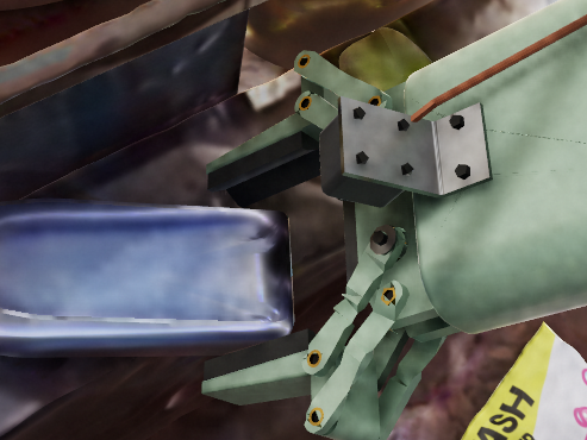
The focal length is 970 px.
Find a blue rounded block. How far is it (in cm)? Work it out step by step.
Pixel: (213, 295)
Edge pixels: (122, 202), (122, 356)
Size in the image = 356 - 202 = 154 px
Real size ≈ 6.0 cm
Depth = focal length × real size / size in the image = 970 × 6.0 / 154 = 37.8 cm
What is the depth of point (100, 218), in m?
0.381
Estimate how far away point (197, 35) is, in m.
0.408
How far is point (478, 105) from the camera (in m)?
0.303
